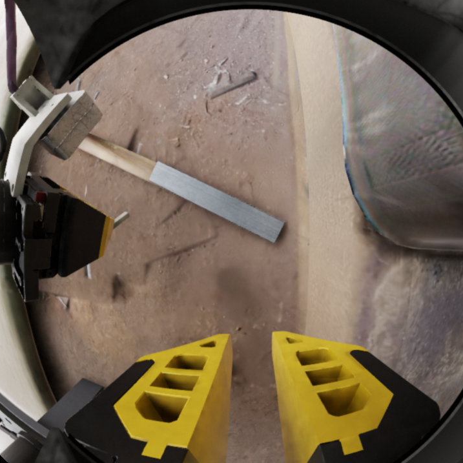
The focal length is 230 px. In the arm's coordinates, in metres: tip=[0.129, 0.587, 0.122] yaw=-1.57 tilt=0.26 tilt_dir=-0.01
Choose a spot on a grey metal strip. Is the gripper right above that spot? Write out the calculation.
Grey metal strip: at (210, 203)
Going straight down, the gripper lands at: (248, 265)
Error right in the picture ≈ -0.036 m
Error up in the picture ≈ 0.069 m
Picture right, in the arm's axes = (cos(yaw), sin(yaw)) = (cos(-1.57), sin(-1.57)) = (0.001, -1.000)
Picture up, in the arm's axes = (-sin(yaw), cos(yaw)) = (1.000, 0.001)
Move = error right × picture right + error up × picture up = -0.036 × (0.001, -1.000) + 0.069 × (1.000, 0.001) = (0.069, 0.036) m
Goal = tip + move = (0.129, 0.587) + (0.069, 0.036) = (0.198, 0.623) m
Distance to move = √(0.069² + 0.036²) = 0.078 m
Lined up (within 0.02 m)? 0.078 ≥ 0.02, so no
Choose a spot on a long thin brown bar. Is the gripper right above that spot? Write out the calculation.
Long thin brown bar: at (145, 166)
Going straight down, the gripper lands at: (248, 265)
Error right in the picture ≈ -0.110 m
Error up in the picture ≈ 0.116 m
Picture right, in the arm's axes = (cos(yaw), sin(yaw)) = (cos(-1.57), sin(-1.57)) = (0.001, -1.000)
Picture up, in the arm's axes = (-sin(yaw), cos(yaw)) = (1.000, 0.001)
Move = error right × picture right + error up × picture up = -0.110 × (0.001, -1.000) + 0.116 × (1.000, 0.001) = (0.116, 0.110) m
Goal = tip + move = (0.129, 0.587) + (0.116, 0.110) = (0.245, 0.697) m
Distance to move = √(0.116² + 0.110²) = 0.160 m
Lined up (within 0.02 m)? 0.160 ≥ 0.02, so no
